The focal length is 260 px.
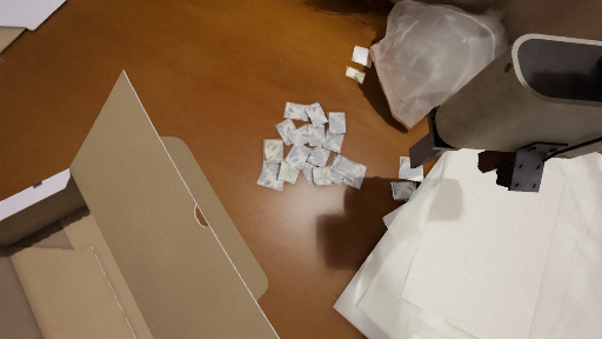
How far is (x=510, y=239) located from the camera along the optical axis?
1.283 ft

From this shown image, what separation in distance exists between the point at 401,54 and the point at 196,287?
397 millimetres

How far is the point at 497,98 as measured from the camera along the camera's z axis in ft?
0.554

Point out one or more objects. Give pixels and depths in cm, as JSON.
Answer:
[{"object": "desiccant packet", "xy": [360, 52], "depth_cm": 47.5}]

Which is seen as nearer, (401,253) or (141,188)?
(141,188)

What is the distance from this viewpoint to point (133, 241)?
0.238m

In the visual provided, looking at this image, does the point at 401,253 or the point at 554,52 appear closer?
the point at 554,52

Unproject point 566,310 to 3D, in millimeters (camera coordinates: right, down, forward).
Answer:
(386, 204, 382)

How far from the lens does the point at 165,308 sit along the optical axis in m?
0.230

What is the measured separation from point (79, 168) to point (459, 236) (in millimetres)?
483

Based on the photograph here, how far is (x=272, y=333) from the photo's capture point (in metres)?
0.176

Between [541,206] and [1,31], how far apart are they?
88.7cm

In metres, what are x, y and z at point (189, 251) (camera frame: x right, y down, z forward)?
(-0.085, 0.063, 0.201)

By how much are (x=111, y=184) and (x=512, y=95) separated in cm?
32.1

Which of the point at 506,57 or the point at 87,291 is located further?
the point at 87,291

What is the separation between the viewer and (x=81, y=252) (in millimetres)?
340

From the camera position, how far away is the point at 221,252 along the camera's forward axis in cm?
18.4

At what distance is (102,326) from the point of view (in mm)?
322
